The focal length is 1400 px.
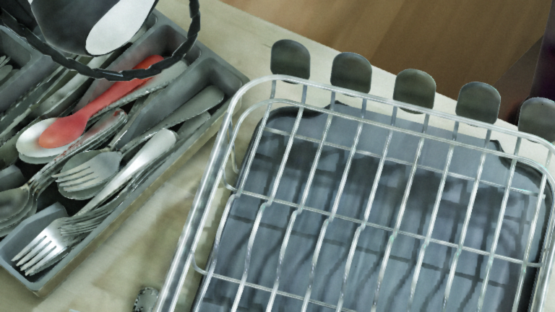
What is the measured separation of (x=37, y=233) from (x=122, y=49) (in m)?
0.220

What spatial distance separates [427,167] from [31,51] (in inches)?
16.50

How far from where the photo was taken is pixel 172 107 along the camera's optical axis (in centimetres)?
141.9

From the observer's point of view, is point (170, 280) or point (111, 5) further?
point (170, 280)

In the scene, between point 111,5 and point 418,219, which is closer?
point 111,5

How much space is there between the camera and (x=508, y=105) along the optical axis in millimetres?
2323

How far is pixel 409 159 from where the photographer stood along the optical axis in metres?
1.385

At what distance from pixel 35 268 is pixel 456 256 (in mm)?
395

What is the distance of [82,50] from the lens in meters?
1.153

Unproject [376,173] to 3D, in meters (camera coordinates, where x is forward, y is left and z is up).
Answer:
(1.377, -0.097, -0.017)

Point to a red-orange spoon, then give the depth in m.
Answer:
(76, 121), 1.408 m

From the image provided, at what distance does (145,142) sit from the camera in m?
1.407

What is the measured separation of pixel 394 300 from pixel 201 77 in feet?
1.022

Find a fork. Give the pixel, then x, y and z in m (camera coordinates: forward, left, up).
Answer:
(210, 97), at (1.433, 0.068, 0.059)

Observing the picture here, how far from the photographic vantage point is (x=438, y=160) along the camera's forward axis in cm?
138.4

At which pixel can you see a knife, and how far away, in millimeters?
(36,103), 1421 millimeters

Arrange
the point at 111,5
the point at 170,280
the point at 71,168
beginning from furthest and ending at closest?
the point at 71,168, the point at 170,280, the point at 111,5

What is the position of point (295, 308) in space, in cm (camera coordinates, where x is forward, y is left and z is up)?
(130.4, -1.7, -14.2)

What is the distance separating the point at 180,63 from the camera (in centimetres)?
144.5

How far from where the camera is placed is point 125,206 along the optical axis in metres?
1.335
